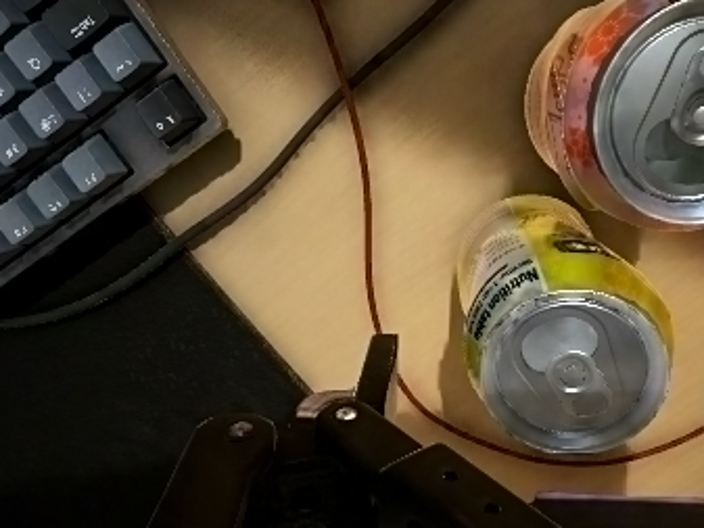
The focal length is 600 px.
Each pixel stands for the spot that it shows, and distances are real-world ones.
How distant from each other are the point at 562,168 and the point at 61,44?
19.0 cm

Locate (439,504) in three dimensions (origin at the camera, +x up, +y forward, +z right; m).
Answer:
(-0.034, 0.083, 0.013)

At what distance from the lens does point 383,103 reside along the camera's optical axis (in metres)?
0.265

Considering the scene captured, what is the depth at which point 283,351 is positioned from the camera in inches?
12.10

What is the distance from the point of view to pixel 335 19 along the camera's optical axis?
0.850 ft

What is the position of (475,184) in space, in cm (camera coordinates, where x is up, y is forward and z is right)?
(3.6, 26.8, 5.7)

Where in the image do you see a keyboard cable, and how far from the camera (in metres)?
[128, 282], 0.297 metres

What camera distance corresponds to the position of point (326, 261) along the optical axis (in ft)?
0.952

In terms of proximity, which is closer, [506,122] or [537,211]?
[537,211]

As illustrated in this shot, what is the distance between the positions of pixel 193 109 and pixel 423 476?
197 millimetres

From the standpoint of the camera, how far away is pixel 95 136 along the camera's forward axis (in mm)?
257

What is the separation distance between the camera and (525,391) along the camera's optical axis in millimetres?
171

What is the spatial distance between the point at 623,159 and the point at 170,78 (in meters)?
0.179

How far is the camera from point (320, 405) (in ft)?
0.417

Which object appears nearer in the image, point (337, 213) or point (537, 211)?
point (537, 211)

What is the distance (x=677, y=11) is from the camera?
5.16 inches

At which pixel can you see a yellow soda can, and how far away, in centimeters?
[581, 330], 16.2 centimeters

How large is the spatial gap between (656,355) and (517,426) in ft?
0.152

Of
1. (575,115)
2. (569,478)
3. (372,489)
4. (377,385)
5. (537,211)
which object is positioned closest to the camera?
(372,489)
